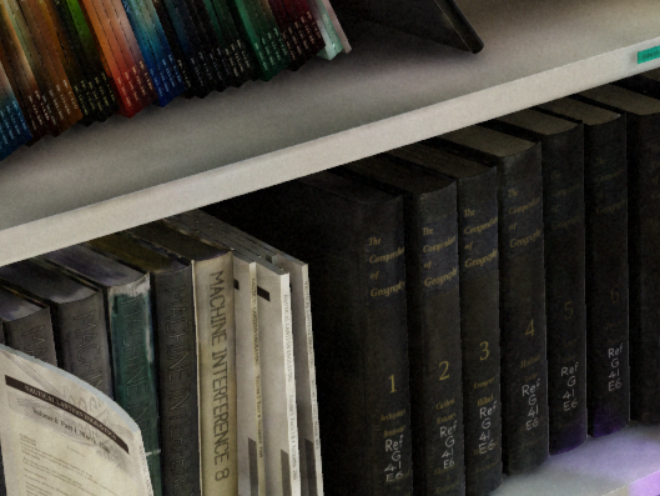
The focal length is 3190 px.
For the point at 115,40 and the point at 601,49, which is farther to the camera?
the point at 601,49

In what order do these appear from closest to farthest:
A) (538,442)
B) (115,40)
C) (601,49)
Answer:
(115,40) → (601,49) → (538,442)

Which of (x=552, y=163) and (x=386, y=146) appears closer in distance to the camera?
(x=386, y=146)

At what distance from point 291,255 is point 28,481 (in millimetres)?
376

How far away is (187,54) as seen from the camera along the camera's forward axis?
2.369m

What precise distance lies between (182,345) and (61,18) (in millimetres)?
296

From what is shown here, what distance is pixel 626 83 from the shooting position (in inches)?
107.28

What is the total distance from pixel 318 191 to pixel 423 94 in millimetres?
148

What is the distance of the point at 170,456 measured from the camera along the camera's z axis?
2.472 metres

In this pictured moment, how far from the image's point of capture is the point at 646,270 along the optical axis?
8.825ft

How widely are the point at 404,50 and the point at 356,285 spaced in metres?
0.187

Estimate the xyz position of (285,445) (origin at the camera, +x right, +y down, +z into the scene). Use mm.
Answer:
(-35, 154, 2489)

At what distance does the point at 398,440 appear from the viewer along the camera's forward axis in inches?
100.25

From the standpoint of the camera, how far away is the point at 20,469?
2262 mm

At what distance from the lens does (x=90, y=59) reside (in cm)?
231.5

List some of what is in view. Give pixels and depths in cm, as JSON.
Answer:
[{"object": "orange magazines", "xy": [119, 61], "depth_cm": 232.7}, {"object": "white journal", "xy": [250, 425], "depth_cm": 251.1}]

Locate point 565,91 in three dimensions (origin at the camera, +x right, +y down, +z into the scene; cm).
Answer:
(18.2, -12.0, 246.3)

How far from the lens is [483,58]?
8.117 ft
